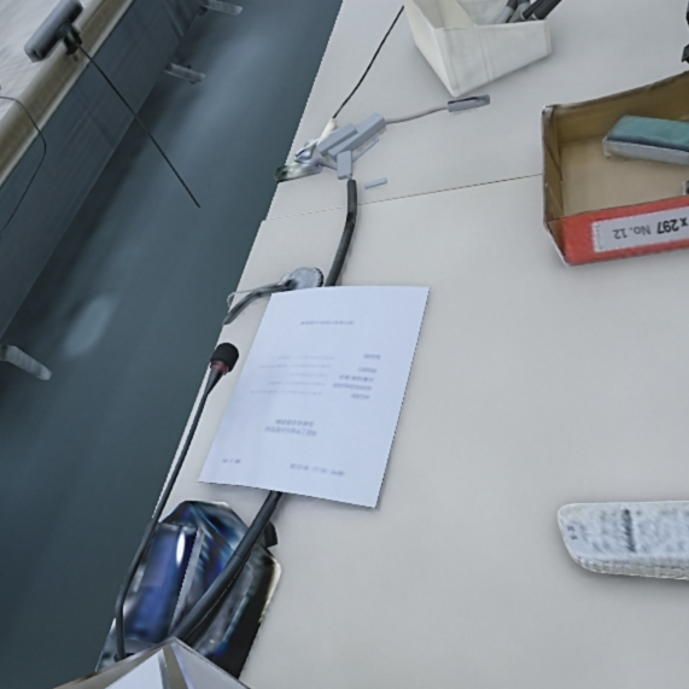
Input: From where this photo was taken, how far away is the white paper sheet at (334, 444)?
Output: 31.4 inches
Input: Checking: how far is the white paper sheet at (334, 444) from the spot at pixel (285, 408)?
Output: 3.3 inches
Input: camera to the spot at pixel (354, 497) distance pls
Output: 29.6 inches
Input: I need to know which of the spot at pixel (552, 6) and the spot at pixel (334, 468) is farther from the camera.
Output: the spot at pixel (552, 6)
